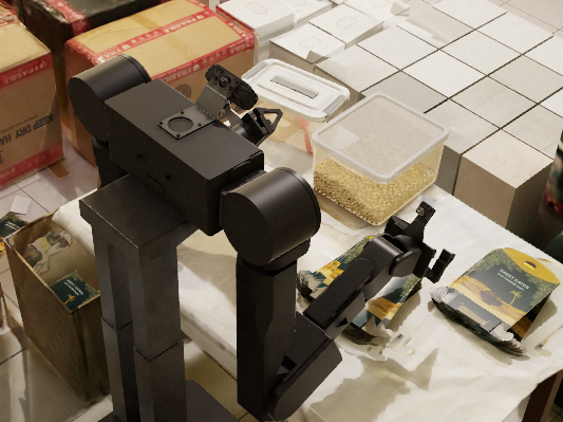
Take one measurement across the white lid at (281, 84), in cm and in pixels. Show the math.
Physical span ~ 25.5 cm
Opposite edges: (248, 71), (341, 110)
Span in the image = sqrt((341 - 248)**2 + (110 - 71)**2) = 101 px
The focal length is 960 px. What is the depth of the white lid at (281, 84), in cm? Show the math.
Distance from the camera = focal length * physical span / span in the image = 960 * 25.5 / 101 = 242.4 cm
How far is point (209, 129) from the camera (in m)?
1.502
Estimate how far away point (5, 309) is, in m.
2.789
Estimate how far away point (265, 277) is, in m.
1.460
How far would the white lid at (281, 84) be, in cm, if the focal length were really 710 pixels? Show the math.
Distance from the camera = focal length * physical span / span in the image = 710 * 25.5 / 101 = 179.3 cm
